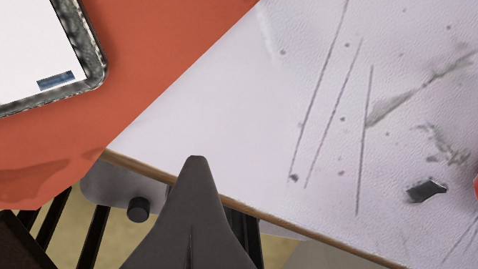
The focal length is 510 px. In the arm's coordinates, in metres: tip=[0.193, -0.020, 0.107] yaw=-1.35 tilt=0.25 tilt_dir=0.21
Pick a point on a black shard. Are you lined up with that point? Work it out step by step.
Black shard: pixel (426, 187)
Spot straight below the gripper: (201, 80)
Error right in the picture ≈ 0.093 m
Error up in the picture ≈ -0.047 m
Picture right, in the arm's axes = (cos(yaw), sin(yaw)) = (cos(-1.35), sin(-1.35)) = (0.219, -0.976)
Picture up, in the arm's axes = (-sin(yaw), cos(yaw)) = (0.976, 0.219)
Move = error right × picture right + error up × picture up = 0.093 × (0.219, -0.976) + (-0.047) × (0.976, 0.219) = (-0.026, -0.101) m
Goal = tip + move = (0.193, -0.020) + (-0.026, -0.101) = (0.167, -0.121) m
Length of the move = √((-0.026)² + (-0.101)²) = 0.104 m
Lined up (within 0.02 m)? 0.104 ≥ 0.02, so no
